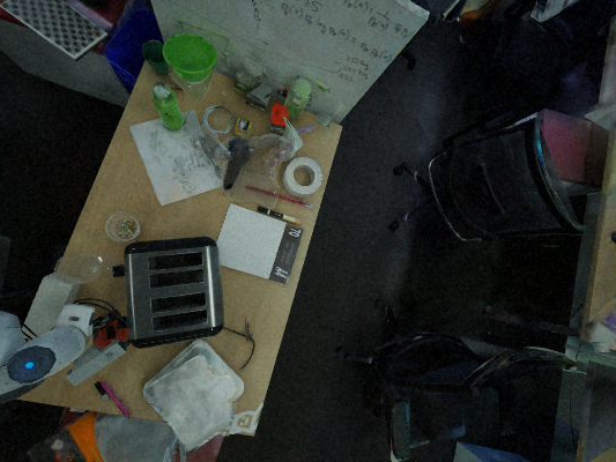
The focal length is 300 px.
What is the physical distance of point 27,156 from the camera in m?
1.542

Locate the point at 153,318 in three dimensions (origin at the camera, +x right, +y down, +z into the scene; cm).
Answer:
(-42.2, 23.8, 81.7)

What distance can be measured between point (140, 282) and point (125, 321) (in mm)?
104

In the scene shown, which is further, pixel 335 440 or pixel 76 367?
pixel 335 440

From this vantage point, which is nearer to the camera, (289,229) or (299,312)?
(289,229)

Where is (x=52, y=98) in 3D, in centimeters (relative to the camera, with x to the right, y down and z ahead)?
(-135.5, -70.6, 159.3)

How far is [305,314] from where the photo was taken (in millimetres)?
1835

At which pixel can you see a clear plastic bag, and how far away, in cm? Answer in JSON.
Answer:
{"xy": [232, 171], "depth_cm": 102.2}

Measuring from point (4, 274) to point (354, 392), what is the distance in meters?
1.781

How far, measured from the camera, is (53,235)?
1.541 meters

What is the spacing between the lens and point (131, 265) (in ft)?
2.590

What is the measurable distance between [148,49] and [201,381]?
1.064 metres

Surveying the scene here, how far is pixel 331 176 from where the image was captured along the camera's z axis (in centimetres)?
195.6

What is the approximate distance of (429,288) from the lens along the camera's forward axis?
2070 millimetres

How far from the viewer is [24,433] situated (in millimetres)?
1443

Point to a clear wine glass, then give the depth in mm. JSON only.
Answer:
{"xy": [76, 270], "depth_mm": 813}

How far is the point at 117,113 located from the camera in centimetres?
166.5

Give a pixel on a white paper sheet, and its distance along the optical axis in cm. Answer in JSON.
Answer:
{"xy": [163, 149], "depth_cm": 100.7}

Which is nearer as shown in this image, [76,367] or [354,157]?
[76,367]

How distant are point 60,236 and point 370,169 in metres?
1.833

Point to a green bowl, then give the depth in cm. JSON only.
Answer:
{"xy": [179, 52], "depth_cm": 92.4}
